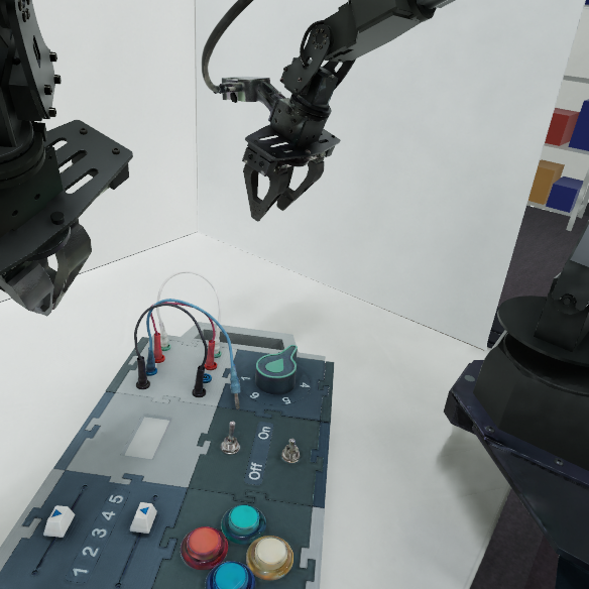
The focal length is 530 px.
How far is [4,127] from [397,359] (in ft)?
2.043

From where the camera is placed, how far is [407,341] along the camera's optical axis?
80.8 centimetres

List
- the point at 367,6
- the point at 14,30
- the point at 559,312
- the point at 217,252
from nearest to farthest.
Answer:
the point at 14,30
the point at 559,312
the point at 367,6
the point at 217,252

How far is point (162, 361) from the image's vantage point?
0.563 meters

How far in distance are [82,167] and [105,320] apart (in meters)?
0.513

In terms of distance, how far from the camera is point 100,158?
31.1 centimetres

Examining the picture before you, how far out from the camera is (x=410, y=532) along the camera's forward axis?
1.661ft

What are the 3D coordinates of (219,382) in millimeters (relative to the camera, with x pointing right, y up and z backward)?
(-77, -90, -541)

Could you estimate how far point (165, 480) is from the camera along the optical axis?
1.396 feet

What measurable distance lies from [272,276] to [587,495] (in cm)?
63.0

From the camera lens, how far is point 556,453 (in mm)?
456

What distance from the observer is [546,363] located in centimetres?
47.1

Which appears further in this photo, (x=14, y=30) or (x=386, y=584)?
(x=386, y=584)

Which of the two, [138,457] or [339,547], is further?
[339,547]

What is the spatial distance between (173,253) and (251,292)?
20.3cm

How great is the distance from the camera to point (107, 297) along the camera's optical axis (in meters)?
0.840

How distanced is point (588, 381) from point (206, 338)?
0.403 m

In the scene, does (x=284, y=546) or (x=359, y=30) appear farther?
(x=359, y=30)

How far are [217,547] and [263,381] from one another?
185mm

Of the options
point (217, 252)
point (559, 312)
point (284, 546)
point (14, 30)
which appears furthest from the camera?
point (217, 252)

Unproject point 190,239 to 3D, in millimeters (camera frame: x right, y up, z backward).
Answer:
(-211, 111, -1069)

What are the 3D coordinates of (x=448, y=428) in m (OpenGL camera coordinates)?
(0.188, -0.163, -0.642)

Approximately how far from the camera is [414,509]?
1.738ft
